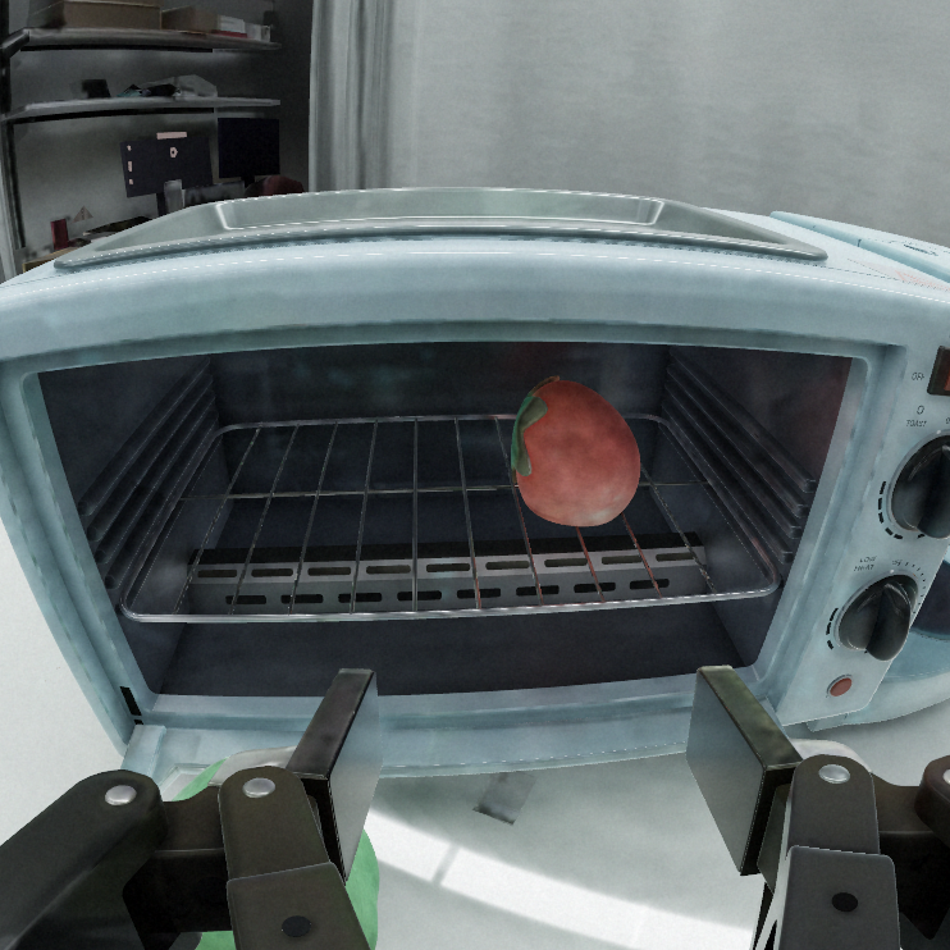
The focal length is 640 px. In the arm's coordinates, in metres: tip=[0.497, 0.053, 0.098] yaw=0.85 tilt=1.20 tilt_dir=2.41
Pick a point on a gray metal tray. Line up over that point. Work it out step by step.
Gray metal tray: at (324, 211)
Going straight down, the gripper lands at: (517, 880)
Gap right in the picture ≈ -0.088 m
Gap up in the picture ≈ 0.202 m
Picture right, in the arm's axes = (cos(yaw), sin(yaw)) = (cos(0.85), sin(0.85)) = (0.660, 0.751)
Picture up, in the arm's axes = (-sin(yaw), cos(yaw)) = (-0.751, 0.660)
Move = gap right × picture right + gap up × picture up = -0.088 × (0.660, 0.751) + 0.202 × (-0.751, 0.660) = (-0.210, 0.067) m
Target = tip + move = (0.497, 0.053) + (-0.210, 0.067) = (0.287, 0.120) m
Length of the move = √((-0.210)² + 0.067²) = 0.220 m
Lined up before the move (within 0.02 m)? 0.220 ≥ 0.02, so no
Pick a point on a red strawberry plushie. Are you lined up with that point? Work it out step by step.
Red strawberry plushie: at (567, 469)
Going straight down, the gripper lands at: (517, 880)
Gap right in the picture ≈ 0.017 m
Gap up in the picture ≈ 0.114 m
Picture right, in the arm's axes = (cos(yaw), sin(yaw)) = (cos(0.85), sin(0.85)) = (0.660, 0.751)
Picture up, in the arm's axes = (-sin(yaw), cos(yaw)) = (-0.751, 0.660)
Move = gap right × picture right + gap up × picture up = 0.017 × (0.660, 0.751) + 0.114 × (-0.751, 0.660) = (-0.074, 0.088) m
Target = tip + move = (0.497, 0.053) + (-0.074, 0.088) = (0.423, 0.141) m
Length of the move = √((-0.074)² + 0.088²) = 0.115 m
Lined up (within 0.02 m)? 0.115 ≥ 0.02, so no
